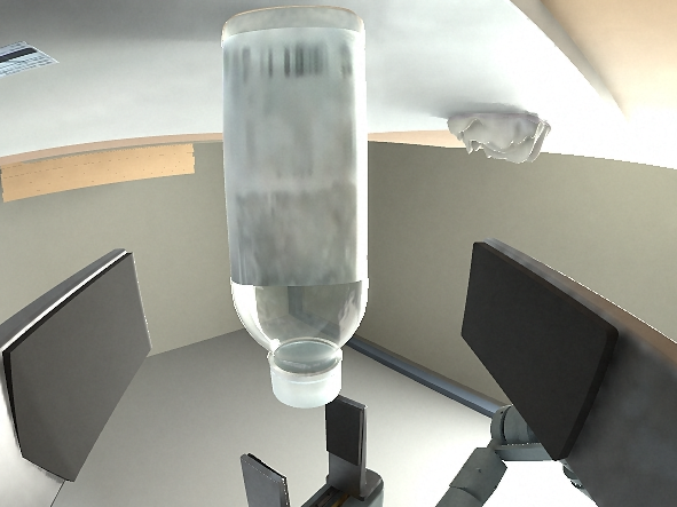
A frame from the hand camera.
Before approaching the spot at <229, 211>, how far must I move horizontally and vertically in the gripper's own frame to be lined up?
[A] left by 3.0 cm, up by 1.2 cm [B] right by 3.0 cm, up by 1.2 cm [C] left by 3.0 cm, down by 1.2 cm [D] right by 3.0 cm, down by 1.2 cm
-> A
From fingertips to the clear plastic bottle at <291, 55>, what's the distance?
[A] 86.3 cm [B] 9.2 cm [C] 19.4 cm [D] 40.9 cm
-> B
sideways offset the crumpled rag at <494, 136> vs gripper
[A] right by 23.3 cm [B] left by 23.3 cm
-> A
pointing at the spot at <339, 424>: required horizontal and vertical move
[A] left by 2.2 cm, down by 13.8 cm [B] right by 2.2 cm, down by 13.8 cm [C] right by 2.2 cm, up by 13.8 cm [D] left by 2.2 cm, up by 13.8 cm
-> B
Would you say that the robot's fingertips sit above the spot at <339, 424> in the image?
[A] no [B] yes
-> B
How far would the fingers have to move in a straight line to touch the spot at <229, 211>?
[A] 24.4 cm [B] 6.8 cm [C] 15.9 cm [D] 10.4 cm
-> B
